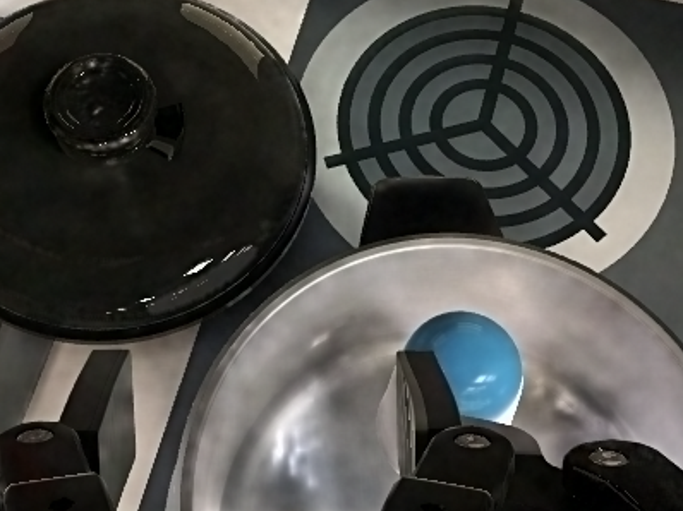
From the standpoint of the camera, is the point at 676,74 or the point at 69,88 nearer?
the point at 69,88

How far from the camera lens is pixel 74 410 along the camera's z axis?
17.3cm

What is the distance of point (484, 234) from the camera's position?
275 mm

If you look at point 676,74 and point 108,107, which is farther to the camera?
point 676,74

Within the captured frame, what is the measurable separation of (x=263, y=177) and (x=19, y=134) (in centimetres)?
7.1

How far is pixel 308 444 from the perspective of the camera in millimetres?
306

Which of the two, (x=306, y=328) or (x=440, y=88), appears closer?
(x=306, y=328)

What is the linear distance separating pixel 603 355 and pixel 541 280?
0.028 m

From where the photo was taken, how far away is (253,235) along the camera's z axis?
0.318m

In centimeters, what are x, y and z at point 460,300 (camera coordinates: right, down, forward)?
(3.1, 1.2, 29.3)

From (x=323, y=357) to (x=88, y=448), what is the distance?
145mm

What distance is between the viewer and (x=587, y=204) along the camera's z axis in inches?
13.49

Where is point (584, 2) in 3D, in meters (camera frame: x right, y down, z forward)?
(0.080, -0.083, 0.375)

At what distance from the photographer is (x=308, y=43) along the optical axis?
0.365 metres

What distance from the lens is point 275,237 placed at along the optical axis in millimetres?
324

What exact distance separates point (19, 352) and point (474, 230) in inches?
5.21

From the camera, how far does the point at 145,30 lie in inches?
13.39
